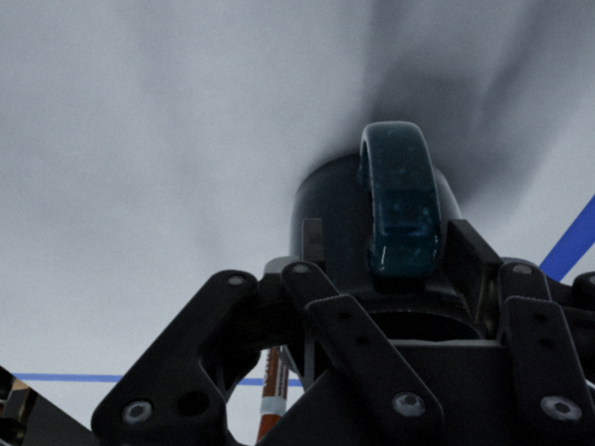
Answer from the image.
Input: Tell me the distance between the camera and the surface at [502, 157]. (in mm) Reply in plain English.
Output: Looks like 236 millimetres.
Input: At what distance from the camera does the surface at [454, 256] appear in mm? Reply in plain English.
Output: Its depth is about 161 millimetres.
Input: how far apart the surface at [436, 320] and the surface at [86, 307]
(in mm) Reply in plain English.
Output: Roughly 286 millimetres.
Input: Calculate the distance from the surface at [241, 238] to the surface at [126, 438]. (in mm) Reply in plain English.
Output: Somewhere around 221 millimetres.
Input: Which one's nearer, the surface at [126, 438] or the surface at [436, 320]? Reply in plain English.
Output: The surface at [126, 438] is nearer.
